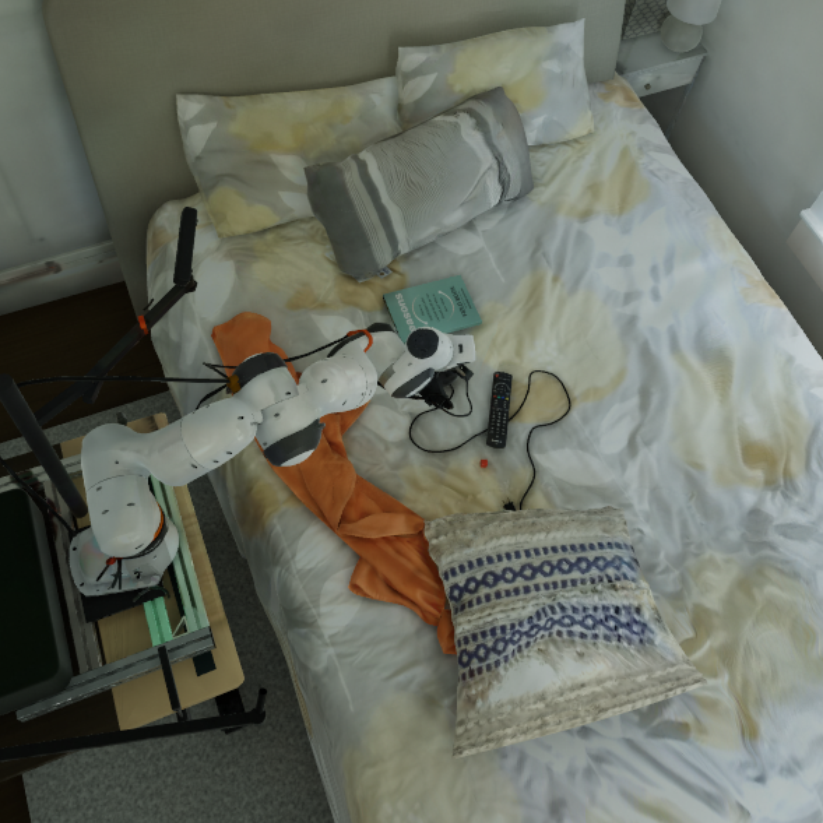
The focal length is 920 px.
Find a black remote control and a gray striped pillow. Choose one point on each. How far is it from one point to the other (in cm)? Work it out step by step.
Black remote control: pixel (496, 436), depth ≈ 231.2 cm
Gray striped pillow: pixel (459, 141), depth ≈ 253.2 cm
Difference in the image plane ≈ 78.3 cm
Depth difference = 253.2 − 231.2 = 22.0 cm
Straight-line distance = √(difference in the image plane² + depth difference²) = √(78.3² + 22.0²) = 81.3 cm
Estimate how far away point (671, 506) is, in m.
2.292
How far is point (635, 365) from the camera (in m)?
2.491
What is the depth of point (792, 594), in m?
2.164
